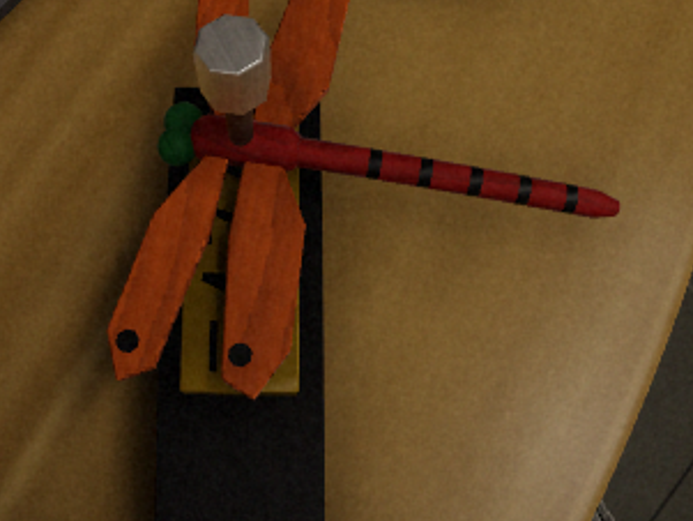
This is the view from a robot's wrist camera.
Question: closer one? the dragonfly at (272, 245) / pixel (613, 97)
Use a full sentence.
Answer: Between the dragonfly at (272, 245) and pixel (613, 97), the one closer to the camera is the dragonfly at (272, 245).

Question: How much distance separates the camera from pixel (233, 337)? Use a full sentence.
Answer: The estimated depth of pixel (233, 337) from the camera is 10.7 cm.

Question: Tell me how far it is between pixel (351, 268) and the dragonfly at (272, 245). Tell me briefly.
Answer: Straight-line distance, pixel (351, 268) to the dragonfly at (272, 245): 3.6 cm.

